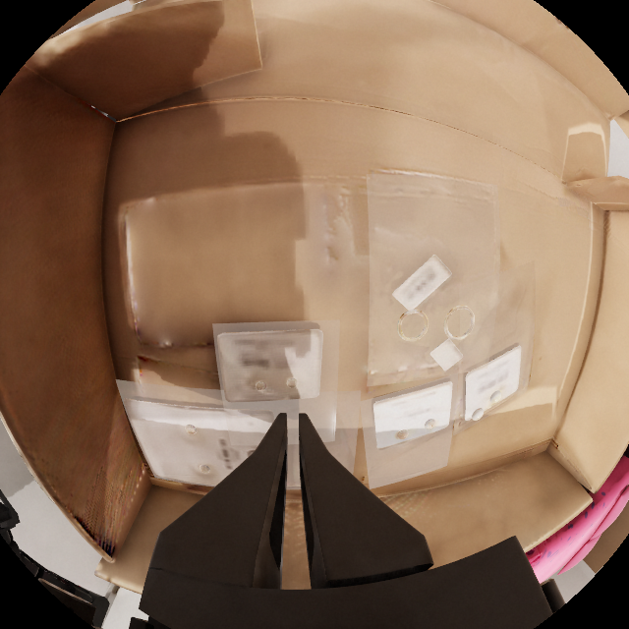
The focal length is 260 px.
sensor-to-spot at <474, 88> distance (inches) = 2.9
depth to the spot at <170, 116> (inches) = 3.0
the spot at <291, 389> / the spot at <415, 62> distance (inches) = 5.9
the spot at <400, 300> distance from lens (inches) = 3.9
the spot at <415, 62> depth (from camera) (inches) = 2.7
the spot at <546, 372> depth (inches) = 4.8
